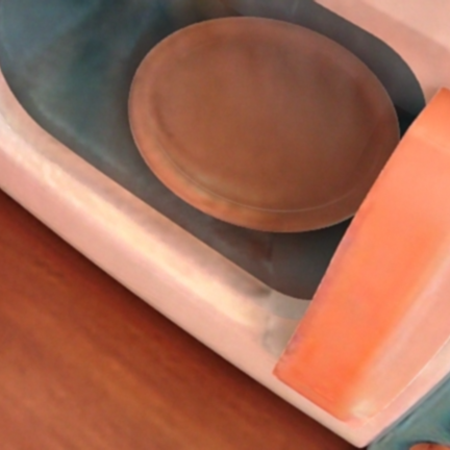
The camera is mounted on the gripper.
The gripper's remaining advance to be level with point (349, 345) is 8.0 cm.
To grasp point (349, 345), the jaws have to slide right.
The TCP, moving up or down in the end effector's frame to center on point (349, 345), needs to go 3.6 cm down.
